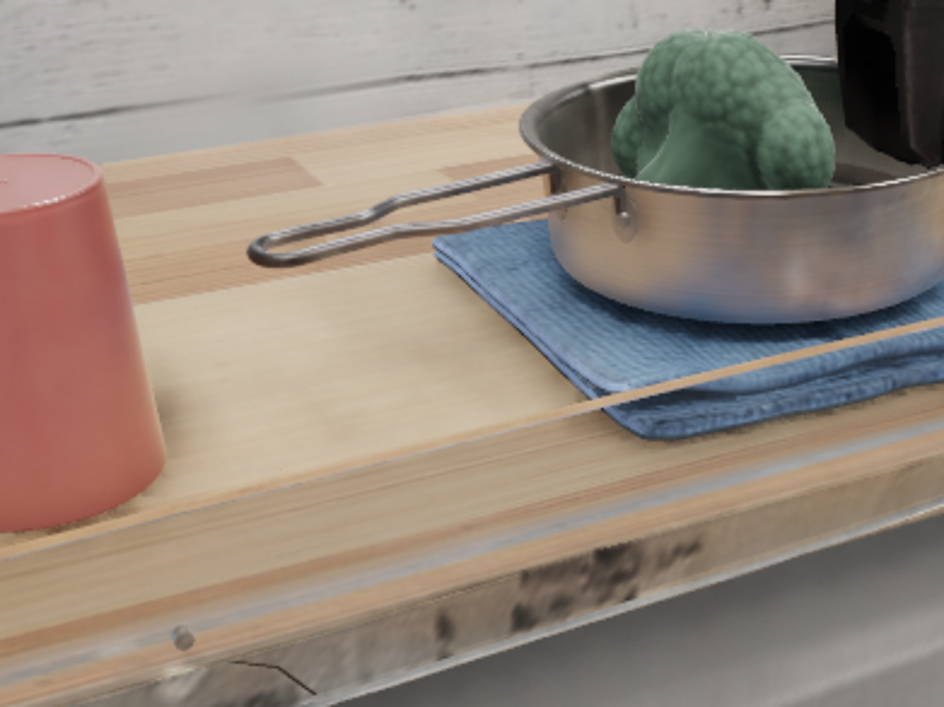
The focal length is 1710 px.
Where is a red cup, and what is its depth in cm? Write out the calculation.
Pixel: (39, 380)
Edge pixels: (9, 154), (43, 528)
Apparent size = sqrt((43 - 9)^2 + (528 - 154)^2) = 376 px
Physical size ≈ 6.2 cm
Depth = focal length * physical size / apparent size = 1710 * 6.2 / 376 = 28.2 cm
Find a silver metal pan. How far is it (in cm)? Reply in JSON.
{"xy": [851, 261], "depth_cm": 31.6}
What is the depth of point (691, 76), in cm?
32.9
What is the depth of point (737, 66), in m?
0.33
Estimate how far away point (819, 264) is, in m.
0.31
